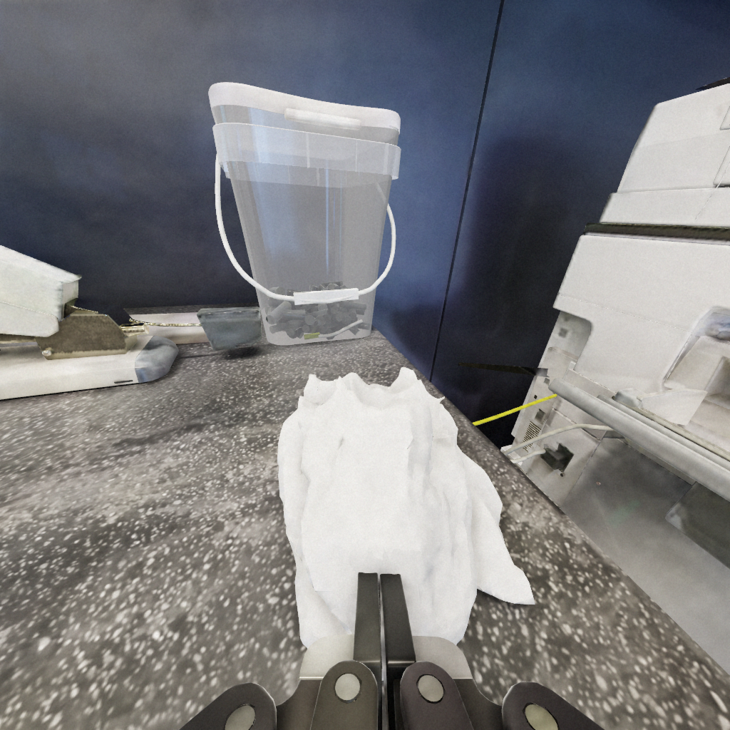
Relative to the jaws, the side-to-side position of the clear plastic bucket at [271, 163] is 3.5 inches to the left.
The approach-axis offset between the TCP and the stapler at [84, 356] is 6.4 inches.
The sideways and vertical offset from the gripper's axis to the stapler at [84, 356] is 11.1 inches to the left and 4.2 inches up.
Along the tool axis, the clear plastic bucket at [271, 163] sits beyond the tool tip by 4.8 inches.
